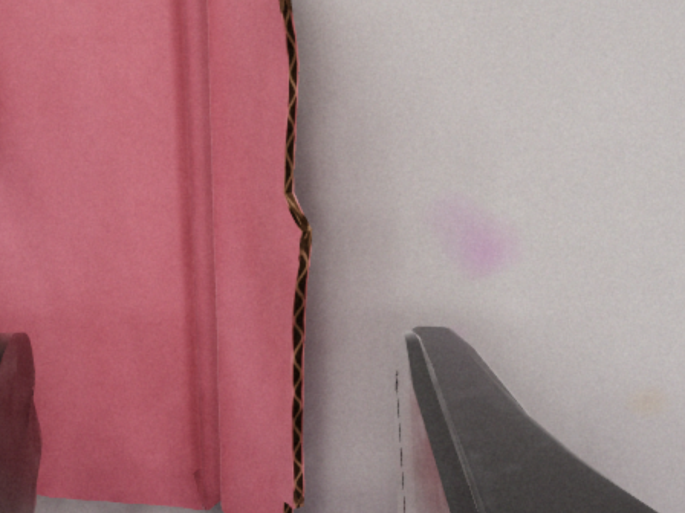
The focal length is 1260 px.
ok so pixel (586, 72) and pixel (60, 437), which one is further away from the camera in this shot
Use a full sentence. Answer: Between pixel (586, 72) and pixel (60, 437), the object deeper in the scene is pixel (60, 437).
ok so pixel (430, 290) and pixel (291, 310), which one is further away from the camera in this shot
Use a full sentence. Answer: Between pixel (430, 290) and pixel (291, 310), the object deeper in the scene is pixel (430, 290).
Give me the range from the camera to pixel (113, 316). Report lengths in centimetres. Tell me briefly. Answer: The image puts pixel (113, 316) at a depth of 14.0 centimetres.
What is the depth value of pixel (242, 309)? Report lengths in centimetres. Tell me briefly. Answer: Judging by eye, pixel (242, 309) is 12.5 centimetres from the camera.
Work out how far pixel (242, 309) is from pixel (586, 72). Report lengths in centimetres. Tell me briefly. Answer: Going straight from pixel (242, 309) to pixel (586, 72) covers 4.1 centimetres.
